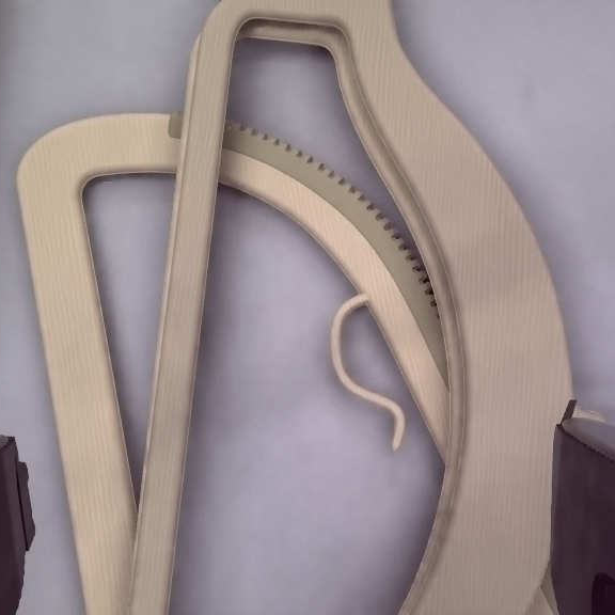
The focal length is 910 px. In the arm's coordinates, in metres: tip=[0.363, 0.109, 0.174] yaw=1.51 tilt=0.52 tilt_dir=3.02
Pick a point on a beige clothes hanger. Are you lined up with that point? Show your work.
Beige clothes hanger: pixel (76, 397)
Spot straight below the gripper: (314, 468)
Offset right in the image ≈ -0.043 m
Offset up in the image ≈ 0.013 m
Image right, in the arm's axes = (cos(yaw), sin(yaw)) = (cos(1.51), sin(1.51)) = (0.061, 0.998)
Image up, in the arm's axes = (-sin(yaw), cos(yaw)) = (-0.998, 0.061)
Move = offset right * image right + offset up * image up = -0.043 * (0.061, 0.998) + 0.013 * (-0.998, 0.061) = (-0.016, -0.042) m
Target = tip + move = (0.363, 0.109) + (-0.016, -0.042) = (0.347, 0.067) m
Distance to move = sqrt((-0.016)^2 + (-0.042)^2) = 0.045 m
Lined up (within 0.02 m)? 0.045 >= 0.02, so no
